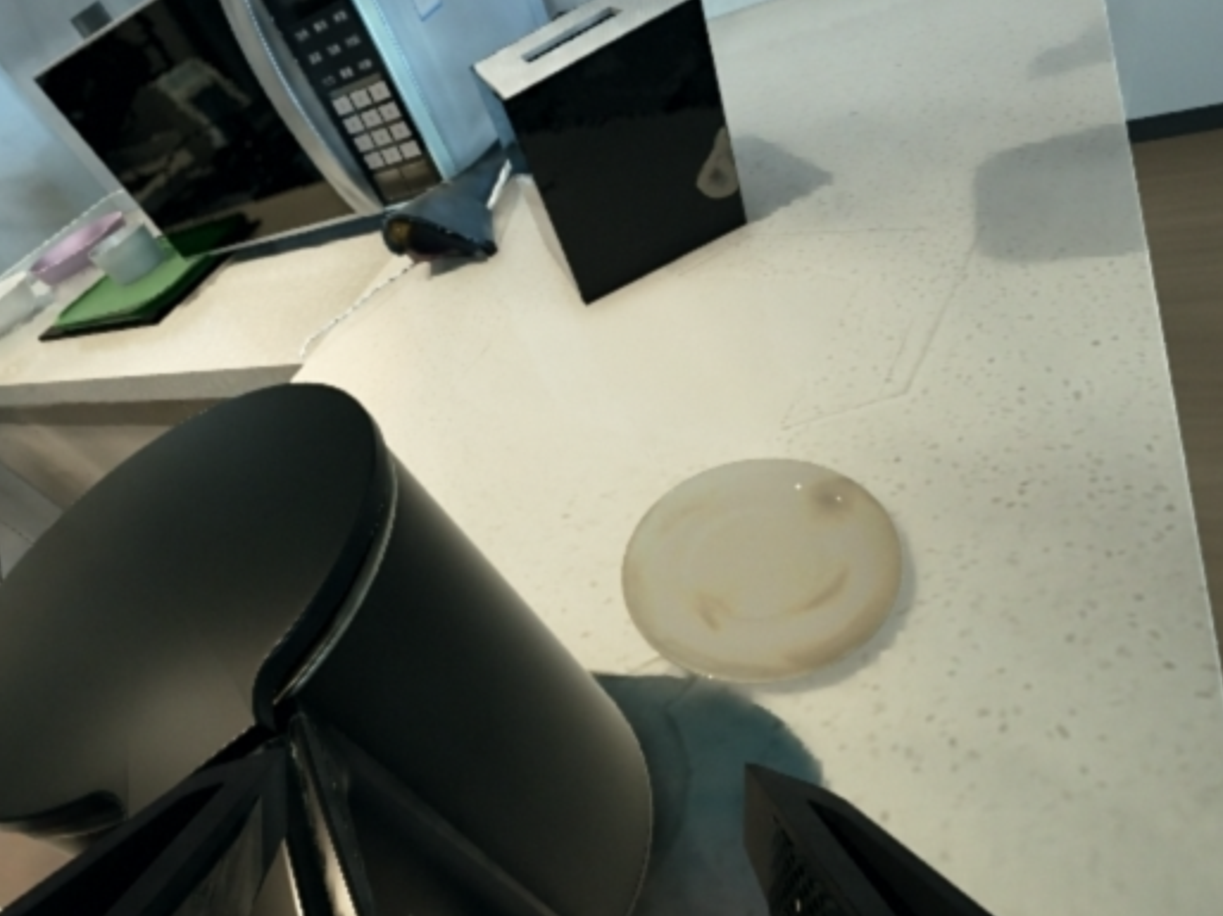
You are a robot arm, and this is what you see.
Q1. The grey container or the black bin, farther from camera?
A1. grey container

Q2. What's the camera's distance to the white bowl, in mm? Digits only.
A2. 1242

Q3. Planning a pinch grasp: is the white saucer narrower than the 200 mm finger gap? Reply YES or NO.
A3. YES

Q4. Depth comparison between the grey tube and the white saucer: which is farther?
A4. grey tube

